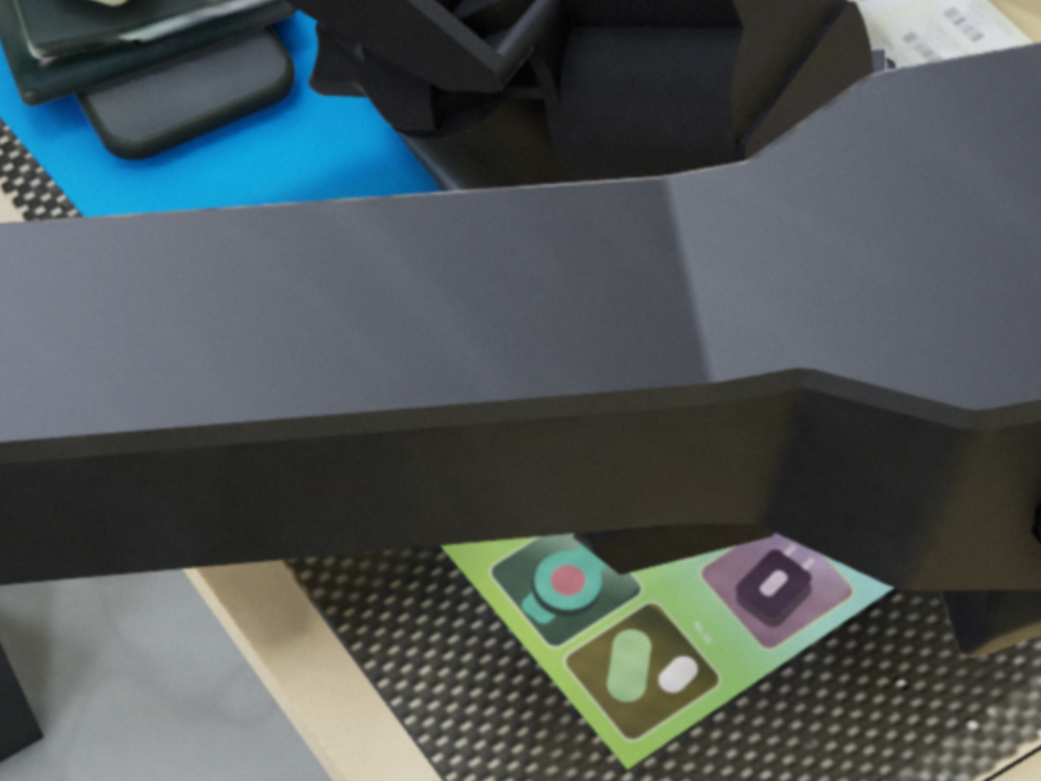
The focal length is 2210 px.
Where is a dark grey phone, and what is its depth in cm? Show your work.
Location: (231, 91)
Edge pixels: (94, 131), (293, 61)
Apparent size = sqrt((293 - 94)^2 + (131 - 61)^2) = 211 px
Actual size ≈ 8.1 cm
Distance = focal length * actual size / apparent size = 2210 * 8.1 / 211 = 84.8 cm
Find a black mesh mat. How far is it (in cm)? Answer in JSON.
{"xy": [854, 762], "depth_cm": 73.0}
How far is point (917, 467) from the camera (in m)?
0.297
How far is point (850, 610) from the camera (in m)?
0.756
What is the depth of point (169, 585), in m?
1.633
